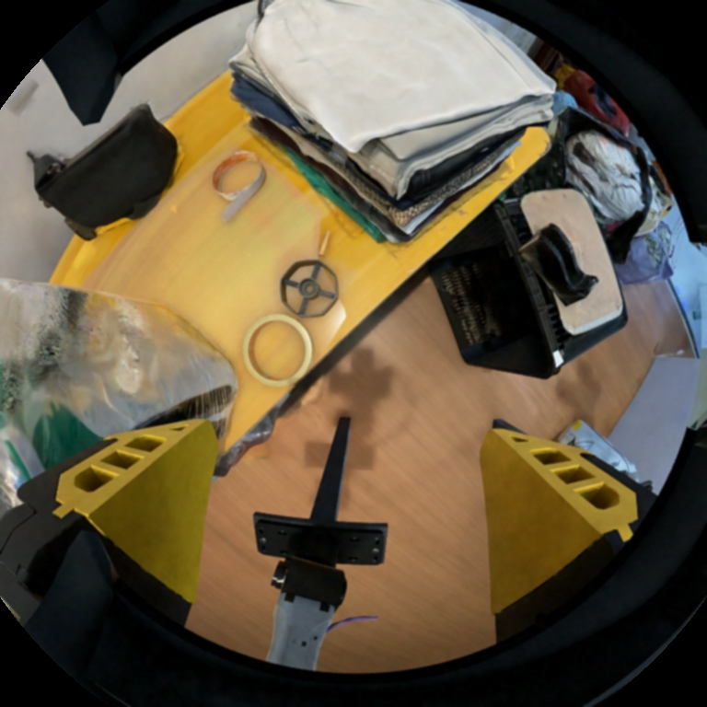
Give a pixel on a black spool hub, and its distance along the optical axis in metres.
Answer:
[284,281], 0.362 metres

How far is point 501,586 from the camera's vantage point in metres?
0.062

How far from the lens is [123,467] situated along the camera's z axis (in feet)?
0.203

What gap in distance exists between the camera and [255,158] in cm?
36.3

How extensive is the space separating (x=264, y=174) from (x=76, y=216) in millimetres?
344

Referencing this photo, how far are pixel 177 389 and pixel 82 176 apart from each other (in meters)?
0.388

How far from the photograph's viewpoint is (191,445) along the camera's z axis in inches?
3.15

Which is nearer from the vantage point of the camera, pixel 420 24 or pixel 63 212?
pixel 420 24

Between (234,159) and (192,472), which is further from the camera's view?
(234,159)

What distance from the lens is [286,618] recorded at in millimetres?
210

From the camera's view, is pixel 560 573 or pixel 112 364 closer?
pixel 560 573

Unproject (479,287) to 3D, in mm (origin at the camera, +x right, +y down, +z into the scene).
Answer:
(486, -254, 1055)

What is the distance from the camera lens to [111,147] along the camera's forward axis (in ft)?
0.833

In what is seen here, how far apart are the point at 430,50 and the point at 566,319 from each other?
546 mm

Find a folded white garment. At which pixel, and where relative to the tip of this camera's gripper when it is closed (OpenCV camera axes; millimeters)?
(333, 63), offset (-16, -281, 73)

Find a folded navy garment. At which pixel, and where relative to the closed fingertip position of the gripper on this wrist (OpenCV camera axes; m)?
(263,98), offset (-0.105, -0.330, 0.151)

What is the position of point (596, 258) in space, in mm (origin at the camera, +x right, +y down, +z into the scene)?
(556, -218, 494)

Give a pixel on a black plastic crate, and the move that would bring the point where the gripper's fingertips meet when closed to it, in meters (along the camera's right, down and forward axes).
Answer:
[542,332], offset (0.381, -0.070, 0.413)

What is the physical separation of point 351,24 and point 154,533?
1.301 feet

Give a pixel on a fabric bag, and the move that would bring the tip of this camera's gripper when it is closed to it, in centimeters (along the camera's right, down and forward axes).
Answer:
(117, 162), offset (-35.4, -31.7, 18.1)

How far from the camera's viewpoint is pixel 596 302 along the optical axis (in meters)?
0.499

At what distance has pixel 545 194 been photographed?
0.492 m

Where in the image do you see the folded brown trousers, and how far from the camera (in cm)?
(389, 225), 32.6 cm
